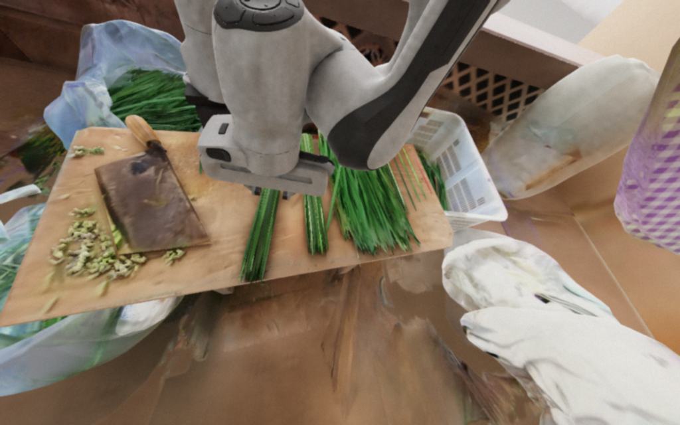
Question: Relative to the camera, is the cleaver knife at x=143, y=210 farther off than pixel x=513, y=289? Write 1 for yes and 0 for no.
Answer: 0

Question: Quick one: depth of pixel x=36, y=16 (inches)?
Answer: 35.4 inches

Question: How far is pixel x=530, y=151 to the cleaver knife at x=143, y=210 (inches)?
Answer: 62.8 inches

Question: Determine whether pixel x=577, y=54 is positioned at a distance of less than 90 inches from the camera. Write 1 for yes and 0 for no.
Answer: 1

